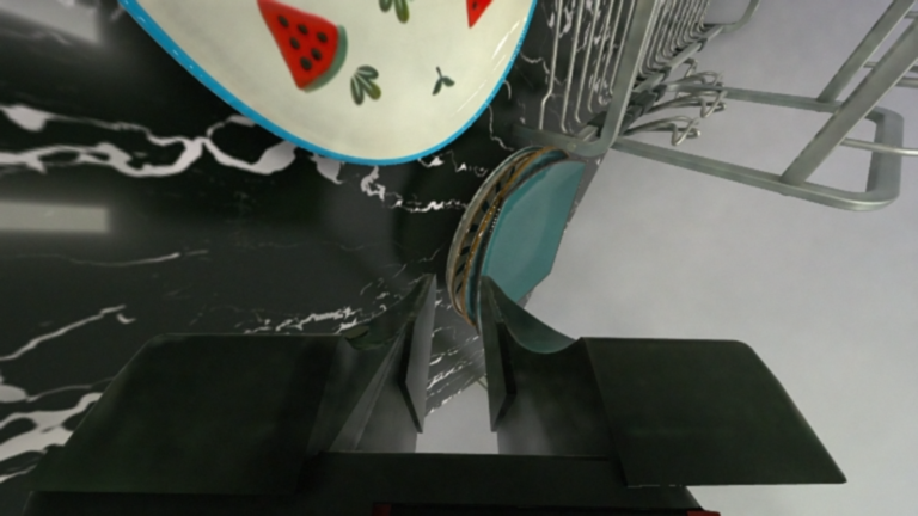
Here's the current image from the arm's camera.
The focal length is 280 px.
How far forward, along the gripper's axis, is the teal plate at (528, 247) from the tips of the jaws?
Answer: The teal plate at (528, 247) is 14.9 cm ahead.
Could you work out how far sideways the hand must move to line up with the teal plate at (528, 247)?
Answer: Best guess: 8.8 cm to the right.
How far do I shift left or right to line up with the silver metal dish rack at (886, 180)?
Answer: I'd say 25.7 cm to the right.
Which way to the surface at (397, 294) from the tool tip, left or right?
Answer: From what I can see, left.
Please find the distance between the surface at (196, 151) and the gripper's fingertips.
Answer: That's about 12.7 cm.
